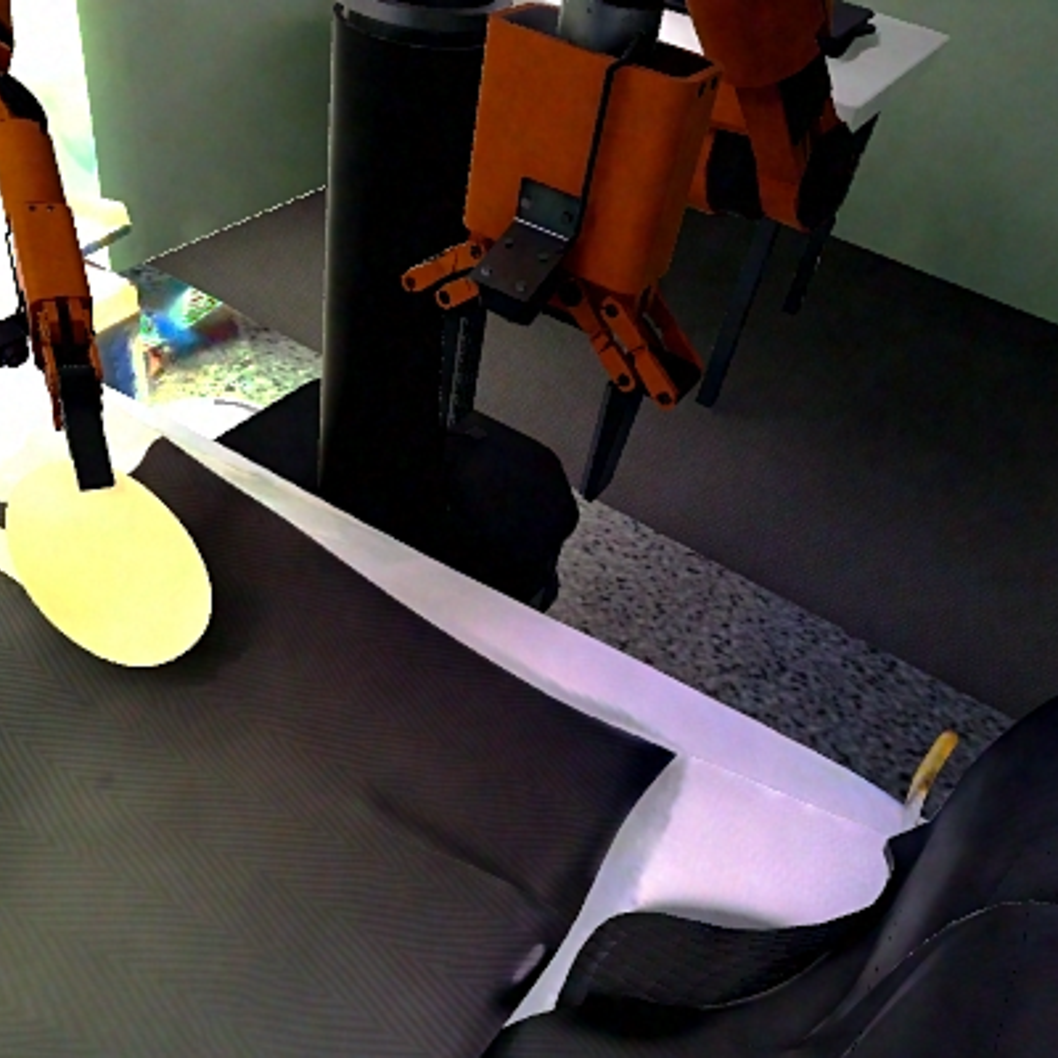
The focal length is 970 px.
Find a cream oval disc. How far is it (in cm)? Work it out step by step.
Position in the image: (133, 577)
Opposite edges: (23, 478), (190, 645)
Size in the image = sqrt((190 - 23)^2 + (645 - 478)^2) = 236 px
Physical size: about 15.2 cm
Distance = focal length * physical size / size in the image = 970 * 15.2 / 236 = 62.5 cm
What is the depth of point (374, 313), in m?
1.02
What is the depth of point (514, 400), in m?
2.19
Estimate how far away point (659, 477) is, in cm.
206.8
